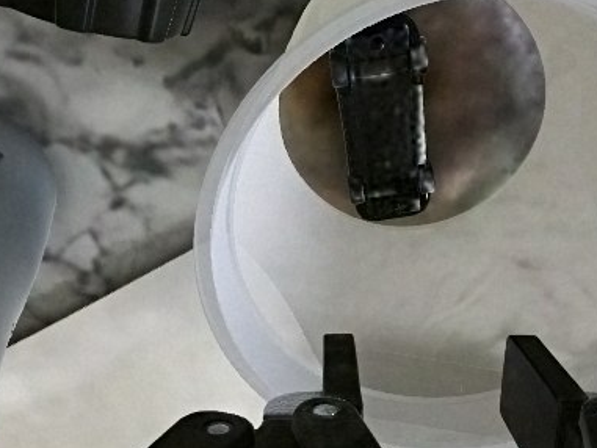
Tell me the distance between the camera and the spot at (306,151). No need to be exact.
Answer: 25cm
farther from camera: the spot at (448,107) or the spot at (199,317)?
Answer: The spot at (199,317)
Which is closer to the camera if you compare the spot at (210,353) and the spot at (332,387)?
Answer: The spot at (332,387)
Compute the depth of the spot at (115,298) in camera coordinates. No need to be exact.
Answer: 31cm
